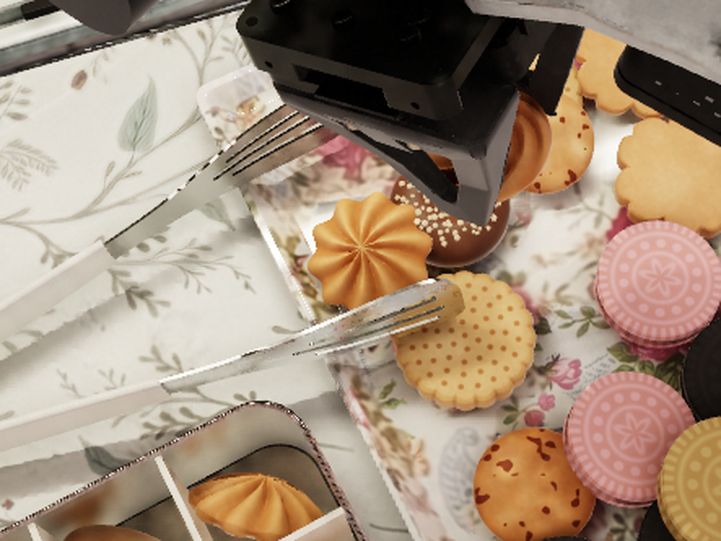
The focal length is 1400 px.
which one closer to camera, the orange star cookie at pixel (362, 258) or the spot at pixel (510, 77)? Reply in plain English. Answer: Closer: the spot at pixel (510, 77)
Where along the depth axis is the yellow round cookie at pixel (474, 364), counting from the camera? (Unit: meters) A rough figure will do. Reply in plain English. Answer: Somewhere near 0.50 m.
Can you tell how far the spot at pixel (8, 279) is from the camera? (Unit: meters) A rough figure will do. Reply in plain English. Answer: That's 0.54 m.
Say the depth of the spot at pixel (222, 272). (Unit: meters) A rough figure will do. Reply in plain English. Answer: About 0.53 m from the camera.
Let me know the depth of the spot at pixel (689, 175). (Unit: meters) A rough figure will do. Reply in plain English. Answer: Close to 0.52 m.
what is distance between the orange star cookie at pixel (362, 258) and the yellow round cookie at pixel (474, 364)
(Unit: meters) A rough figure will do. Reply in plain English. Answer: About 0.06 m apart.
